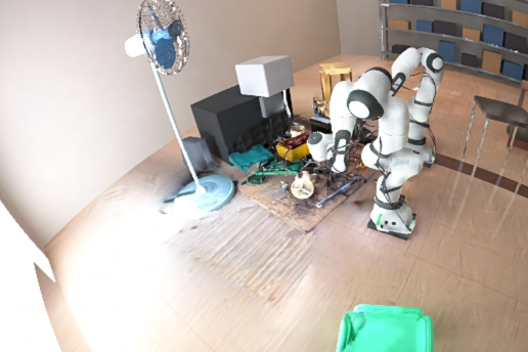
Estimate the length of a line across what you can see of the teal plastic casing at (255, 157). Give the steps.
Real span ≈ 24.7 cm
Opposite edges: (234, 165), (270, 152)
Span in pixels = sqrt((270 - 234)^2 + (165 - 152)^2) = 38 px
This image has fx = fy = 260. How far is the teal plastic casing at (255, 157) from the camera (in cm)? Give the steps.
Depth = focal length * real span / span in pixels = 260 * 24.7 / 38 = 169.0 cm
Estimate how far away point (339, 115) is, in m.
0.875
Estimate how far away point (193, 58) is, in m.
2.231
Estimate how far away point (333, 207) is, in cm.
133.8
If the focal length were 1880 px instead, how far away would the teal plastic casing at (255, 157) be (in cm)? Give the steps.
Depth = focal length * real span / span in pixels = 1880 * 24.7 / 38 = 1222.0 cm
